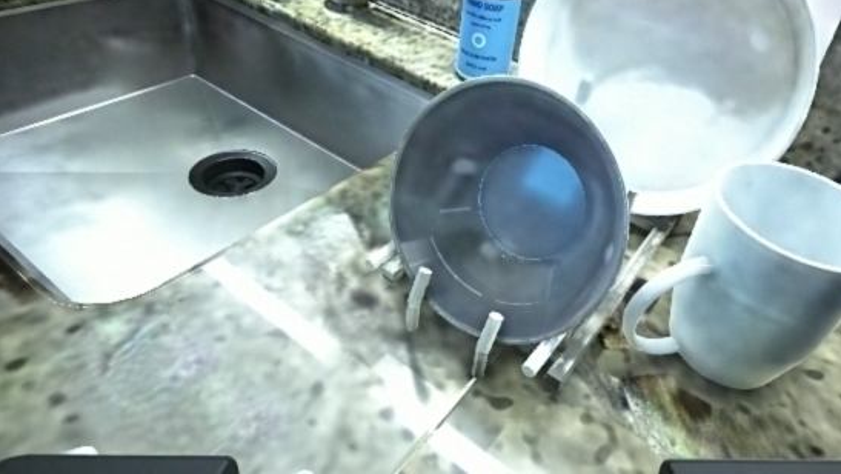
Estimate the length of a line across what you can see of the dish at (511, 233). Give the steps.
Physical size ~ 14.5 cm
Edges: (508, 75), (508, 344)
Size in pixels = 344 - 75 = 269 px
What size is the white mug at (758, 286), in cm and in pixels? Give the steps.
Physical size ~ 13.6 cm
Edges: (699, 373), (831, 180)
Size in pixels = sqrt((831 - 699)**2 + (373 - 180)**2) = 234 px
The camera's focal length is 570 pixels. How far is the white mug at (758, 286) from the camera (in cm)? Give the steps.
Distance = focal length * physical size / size in pixels = 570 * 13.6 / 234 = 33.1 cm
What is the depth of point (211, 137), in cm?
73.6
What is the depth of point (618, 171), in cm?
27.0
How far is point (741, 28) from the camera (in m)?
0.407
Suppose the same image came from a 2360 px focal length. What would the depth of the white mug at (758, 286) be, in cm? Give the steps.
Distance = focal length * physical size / size in pixels = 2360 * 13.6 / 234 = 137.2 cm
